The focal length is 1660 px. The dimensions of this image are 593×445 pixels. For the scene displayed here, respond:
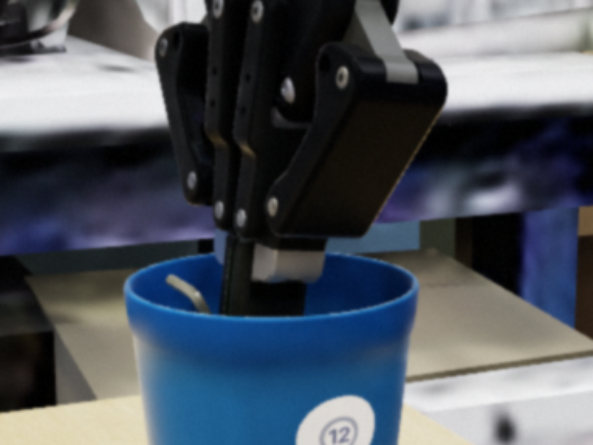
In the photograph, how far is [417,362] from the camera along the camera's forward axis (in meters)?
0.963

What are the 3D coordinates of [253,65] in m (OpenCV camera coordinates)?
(-0.012, -0.042, 0.448)

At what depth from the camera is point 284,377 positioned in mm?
442

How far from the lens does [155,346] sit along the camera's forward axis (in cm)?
45.4

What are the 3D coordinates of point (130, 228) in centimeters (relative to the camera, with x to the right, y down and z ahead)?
(-10.5, 0.4, 104.8)

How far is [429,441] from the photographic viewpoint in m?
0.706

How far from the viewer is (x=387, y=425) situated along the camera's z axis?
46.7cm

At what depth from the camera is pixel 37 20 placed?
119.1cm

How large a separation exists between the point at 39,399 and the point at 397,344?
62.6 centimetres

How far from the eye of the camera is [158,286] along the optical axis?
49.9 centimetres

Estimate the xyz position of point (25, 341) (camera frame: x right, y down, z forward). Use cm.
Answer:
(-17.1, 7.5, 104.1)

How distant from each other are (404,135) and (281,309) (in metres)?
0.075

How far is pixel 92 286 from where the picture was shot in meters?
1.150

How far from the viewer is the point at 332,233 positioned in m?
0.446
